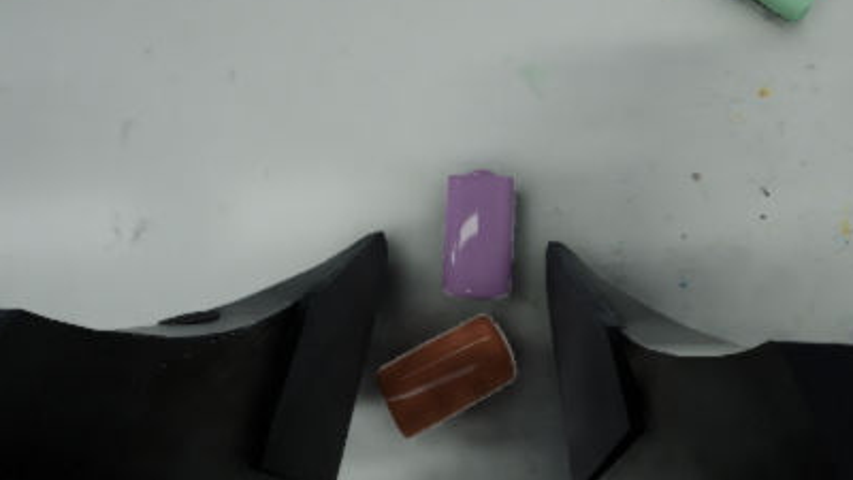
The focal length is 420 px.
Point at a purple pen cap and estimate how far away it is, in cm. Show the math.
Position in the image: (472, 197)
Edge pixels: (476, 300), (481, 170)
Size in the image = sqrt((481 - 476)^2 + (300 - 170)^2) = 130 px
Actual size ≈ 4.2 cm
Depth = focal length * actual size / size in the image = 420 * 4.2 / 130 = 13.6 cm
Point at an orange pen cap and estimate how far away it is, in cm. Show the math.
Position in the image: (463, 365)
Edge pixels: (388, 406), (507, 342)
Size in the image = sqrt((507 - 388)^2 + (406 - 342)^2) = 135 px
Actual size ≈ 4.1 cm
Depth = focal length * actual size / size in the image = 420 * 4.1 / 135 = 12.8 cm
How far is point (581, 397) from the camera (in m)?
0.098
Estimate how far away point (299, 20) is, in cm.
16.9
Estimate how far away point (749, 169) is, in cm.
16.0
